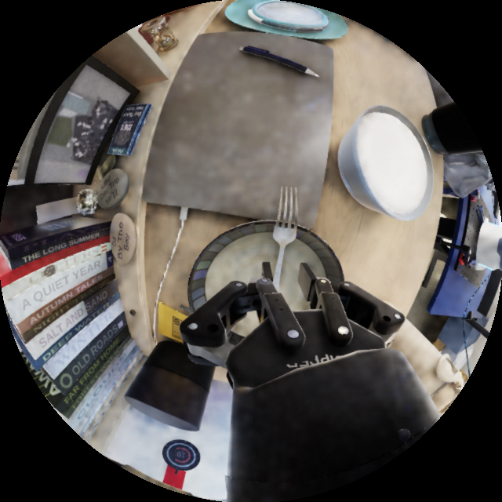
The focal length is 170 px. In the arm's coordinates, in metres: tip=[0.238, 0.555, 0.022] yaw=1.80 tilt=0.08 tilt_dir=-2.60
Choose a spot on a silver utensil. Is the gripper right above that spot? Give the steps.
Silver utensil: pixel (283, 240)
Where the gripper would land: (279, 258)
Error right in the image ≈ 0.001 m
Error up in the image ≈ 0.025 m
Image right, in the arm's axes = (cos(yaw), sin(yaw)) = (cos(1.80), sin(1.80)) = (-0.227, 0.974)
Image up, in the arm's axes = (-sin(yaw), cos(yaw)) = (-0.974, -0.227)
Move = error right × image right + error up × image up = 0.001 × (-0.227, 0.974) + 0.025 × (-0.974, -0.227) = (-0.025, -0.005) m
Goal = tip + move = (0.238, 0.555) + (-0.025, -0.005) = (0.213, 0.550) m
Distance to move = √((-0.025)² + (-0.005)²) = 0.025 m
Lined up (within 0.02 m)? 0.025 ≥ 0.02, so no
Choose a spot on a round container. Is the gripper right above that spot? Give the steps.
Round container: pixel (387, 157)
Where the gripper would land: (279, 258)
Error right in the image ≈ 0.127 m
Error up in the image ≈ 0.140 m
Image right, in the arm's axes = (cos(yaw), sin(yaw)) = (cos(1.80), sin(1.80)) = (-0.227, 0.974)
Image up, in the arm's axes = (-sin(yaw), cos(yaw)) = (-0.974, -0.227)
Move = error right × image right + error up × image up = 0.127 × (-0.227, 0.974) + 0.140 × (-0.974, -0.227) = (-0.165, 0.092) m
Goal = tip + move = (0.238, 0.555) + (-0.165, 0.092) = (0.073, 0.647) m
Distance to move = √((-0.165)² + 0.092²) = 0.189 m
Lined up (within 0.02 m)? 0.189 ≥ 0.02, so no
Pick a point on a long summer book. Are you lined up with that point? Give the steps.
Long summer book: pixel (101, 232)
Where the gripper would land: (279, 258)
Error right in the image ≈ -0.281 m
Error up in the image ≈ 0.030 m
Image right, in the arm's axes = (cos(yaw), sin(yaw)) = (cos(1.80), sin(1.80)) = (-0.227, 0.974)
Image up, in the arm's axes = (-sin(yaw), cos(yaw)) = (-0.974, -0.227)
Move = error right × image right + error up × image up = -0.281 × (-0.227, 0.974) + 0.030 × (-0.974, -0.227) = (0.035, -0.281) m
Goal = tip + move = (0.238, 0.555) + (0.035, -0.281) = (0.273, 0.274) m
Distance to move = √(0.035² + (-0.281)²) = 0.283 m
Lined up (within 0.02 m)? 0.283 ≥ 0.02, so no
